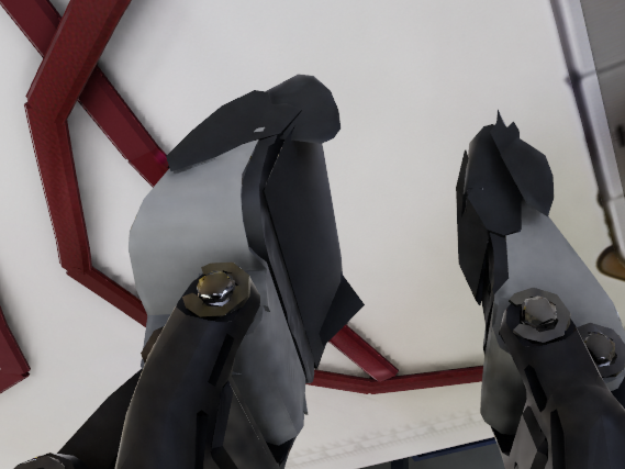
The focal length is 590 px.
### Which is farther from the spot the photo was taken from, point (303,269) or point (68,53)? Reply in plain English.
That would be point (68,53).

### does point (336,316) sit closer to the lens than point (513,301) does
no

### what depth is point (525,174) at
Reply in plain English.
Point (525,174) sits about 10.0cm away.

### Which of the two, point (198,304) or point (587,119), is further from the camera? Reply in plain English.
Point (587,119) is further.

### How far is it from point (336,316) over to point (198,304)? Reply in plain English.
Straight line: 5.2cm.

